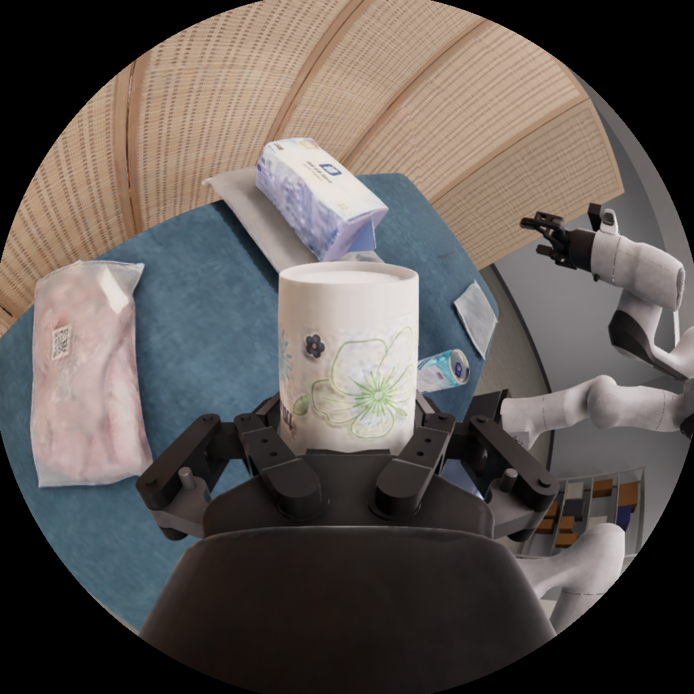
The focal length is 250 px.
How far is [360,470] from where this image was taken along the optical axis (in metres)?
0.07

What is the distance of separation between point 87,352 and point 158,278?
5.97 inches

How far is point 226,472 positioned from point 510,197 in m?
1.49

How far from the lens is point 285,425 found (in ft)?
0.33

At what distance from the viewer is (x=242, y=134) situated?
0.50 m

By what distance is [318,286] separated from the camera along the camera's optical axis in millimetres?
67

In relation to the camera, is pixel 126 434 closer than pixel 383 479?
No

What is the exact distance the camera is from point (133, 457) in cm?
17.0

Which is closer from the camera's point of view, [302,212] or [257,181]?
[302,212]

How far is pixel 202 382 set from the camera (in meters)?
0.28

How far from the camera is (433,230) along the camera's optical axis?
2.496 feet

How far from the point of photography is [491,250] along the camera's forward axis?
123.5 cm

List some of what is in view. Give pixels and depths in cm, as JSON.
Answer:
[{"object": "light blue drink can", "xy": [453, 366], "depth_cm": 32.6}, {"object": "grey frosted bag", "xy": [251, 209], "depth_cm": 33.9}]

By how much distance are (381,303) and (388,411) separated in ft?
0.13

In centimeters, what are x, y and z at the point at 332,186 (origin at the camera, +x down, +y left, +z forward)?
(-22.7, 2.1, 29.8)

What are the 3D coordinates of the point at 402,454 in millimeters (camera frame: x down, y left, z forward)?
(34, -18, 72)

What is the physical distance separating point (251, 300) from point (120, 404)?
0.23 m

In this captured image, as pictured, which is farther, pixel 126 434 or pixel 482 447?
pixel 126 434
